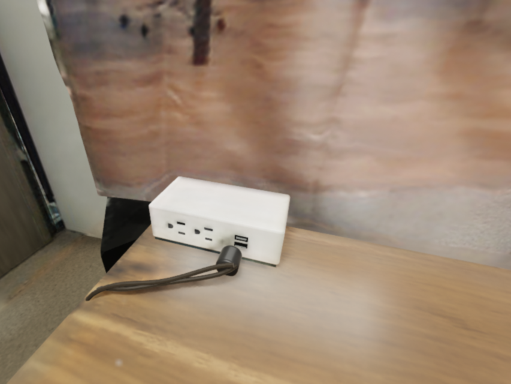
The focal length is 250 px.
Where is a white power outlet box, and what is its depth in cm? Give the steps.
Location: (186, 222)
Edges: (150, 216), (283, 239)
Apparent span = √((283 - 150)² + (239 - 216)²) = 135 px
Actual span ≈ 13.8 cm
Distance = focal length × actual span / apparent span = 250 × 13.8 / 135 = 25.6 cm
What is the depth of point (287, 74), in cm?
27.0
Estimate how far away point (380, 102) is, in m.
0.264
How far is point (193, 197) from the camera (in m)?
0.274
